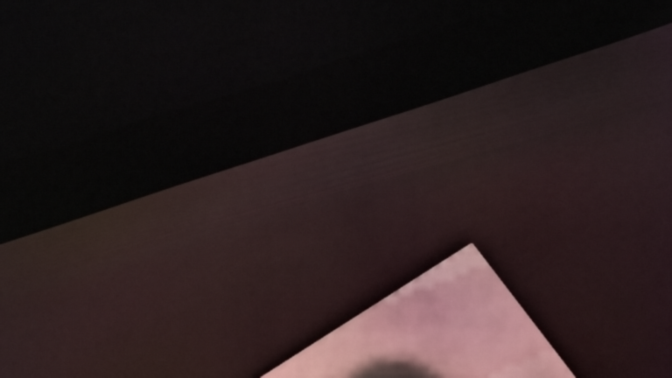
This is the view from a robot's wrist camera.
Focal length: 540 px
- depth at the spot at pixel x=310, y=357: 21.1 cm
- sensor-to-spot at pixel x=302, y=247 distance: 23.7 cm
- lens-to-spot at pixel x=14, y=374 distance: 22.0 cm
